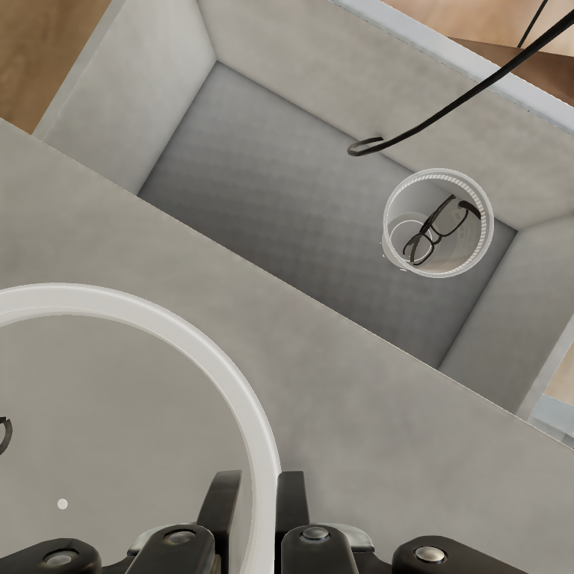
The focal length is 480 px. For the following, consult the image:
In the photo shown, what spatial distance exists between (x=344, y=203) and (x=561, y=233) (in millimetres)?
259

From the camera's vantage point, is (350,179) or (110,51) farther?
(350,179)

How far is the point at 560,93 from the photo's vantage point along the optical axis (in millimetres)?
683

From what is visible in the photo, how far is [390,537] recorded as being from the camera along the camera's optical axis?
0.504 feet

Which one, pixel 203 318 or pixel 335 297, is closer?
pixel 203 318

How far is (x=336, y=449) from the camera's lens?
155 millimetres

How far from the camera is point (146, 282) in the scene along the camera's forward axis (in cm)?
15.7

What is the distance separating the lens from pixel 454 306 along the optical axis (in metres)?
0.635

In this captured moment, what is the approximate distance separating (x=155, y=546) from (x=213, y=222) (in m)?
0.589

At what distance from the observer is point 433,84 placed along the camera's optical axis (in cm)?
42.7

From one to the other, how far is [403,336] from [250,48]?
0.405 meters

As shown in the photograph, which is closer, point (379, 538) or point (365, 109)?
point (379, 538)

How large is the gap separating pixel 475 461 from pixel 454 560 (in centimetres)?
8.7

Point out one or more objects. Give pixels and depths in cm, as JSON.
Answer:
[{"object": "folded dark eyeglasses", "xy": [419, 249], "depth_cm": 60.8}]

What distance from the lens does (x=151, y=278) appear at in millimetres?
157

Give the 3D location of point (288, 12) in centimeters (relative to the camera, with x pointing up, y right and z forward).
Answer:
(25.6, 0.1, 44.7)

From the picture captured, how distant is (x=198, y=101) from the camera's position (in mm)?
653

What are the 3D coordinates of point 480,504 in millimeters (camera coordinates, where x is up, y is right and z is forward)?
(-70, 62, 153)
